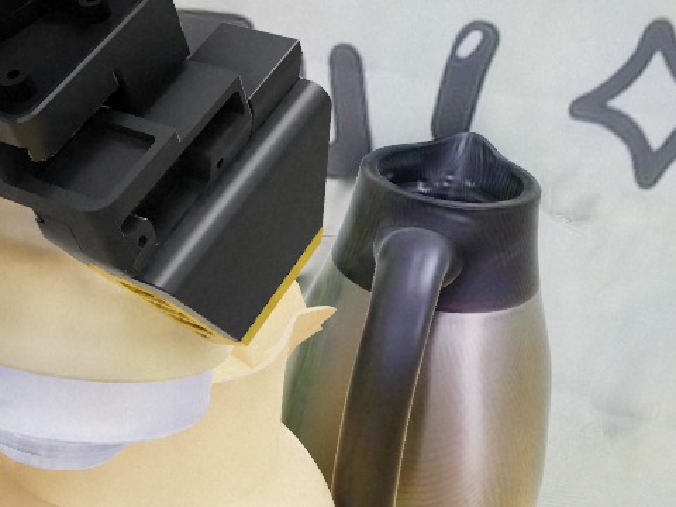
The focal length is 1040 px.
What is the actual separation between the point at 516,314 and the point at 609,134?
0.369 feet

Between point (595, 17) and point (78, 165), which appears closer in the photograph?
point (78, 165)

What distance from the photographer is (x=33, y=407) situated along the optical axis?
0.792 feet

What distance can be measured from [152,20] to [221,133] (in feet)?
0.084

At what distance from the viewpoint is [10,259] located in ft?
0.766

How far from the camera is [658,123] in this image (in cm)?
48.0

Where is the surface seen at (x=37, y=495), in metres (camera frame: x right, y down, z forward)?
(-0.094, 0.075, 0.321)

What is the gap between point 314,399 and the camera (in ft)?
1.445

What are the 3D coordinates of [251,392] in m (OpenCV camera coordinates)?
(-0.027, 0.043, 0.321)

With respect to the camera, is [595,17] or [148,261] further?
[595,17]

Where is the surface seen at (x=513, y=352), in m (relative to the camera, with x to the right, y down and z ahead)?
(0.072, 0.041, 0.429)

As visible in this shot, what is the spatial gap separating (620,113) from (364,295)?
15.4cm

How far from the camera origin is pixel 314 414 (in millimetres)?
441

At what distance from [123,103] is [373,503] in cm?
23.0

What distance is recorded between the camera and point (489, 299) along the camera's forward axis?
418 millimetres

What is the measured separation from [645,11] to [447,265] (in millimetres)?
158

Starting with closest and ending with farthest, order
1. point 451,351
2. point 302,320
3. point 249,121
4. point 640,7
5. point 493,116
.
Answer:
point 249,121
point 302,320
point 451,351
point 640,7
point 493,116

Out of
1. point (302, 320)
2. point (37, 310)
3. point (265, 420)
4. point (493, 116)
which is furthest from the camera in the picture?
point (493, 116)

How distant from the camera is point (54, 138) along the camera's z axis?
0.580ft

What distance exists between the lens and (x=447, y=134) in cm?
50.4

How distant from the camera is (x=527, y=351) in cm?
43.5

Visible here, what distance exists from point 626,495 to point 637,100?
0.694 ft
